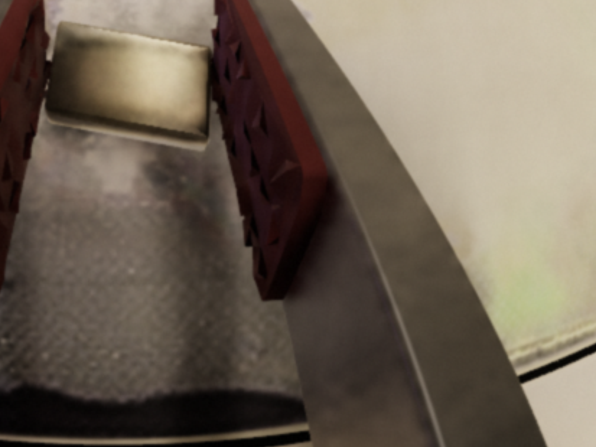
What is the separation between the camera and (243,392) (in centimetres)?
8.3

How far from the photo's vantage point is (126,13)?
8.5cm

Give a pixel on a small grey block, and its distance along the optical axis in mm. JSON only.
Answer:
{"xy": [113, 95], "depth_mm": 64}

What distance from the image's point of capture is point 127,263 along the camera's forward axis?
0.263 feet

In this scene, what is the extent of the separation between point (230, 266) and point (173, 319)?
13mm

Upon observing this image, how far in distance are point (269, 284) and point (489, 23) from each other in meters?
0.10

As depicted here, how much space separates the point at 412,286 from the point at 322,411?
0.01 meters

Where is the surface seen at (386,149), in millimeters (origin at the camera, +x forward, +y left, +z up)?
(41, -7, 6)

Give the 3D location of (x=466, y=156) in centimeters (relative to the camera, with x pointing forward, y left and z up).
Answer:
(10.4, -3.6, 1.2)

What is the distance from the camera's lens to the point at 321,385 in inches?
1.56

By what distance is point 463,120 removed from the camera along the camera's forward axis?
0.10 m

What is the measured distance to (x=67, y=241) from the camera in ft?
0.25

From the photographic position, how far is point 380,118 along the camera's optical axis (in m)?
0.10

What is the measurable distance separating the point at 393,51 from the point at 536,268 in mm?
56

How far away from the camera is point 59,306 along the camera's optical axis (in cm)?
7.6
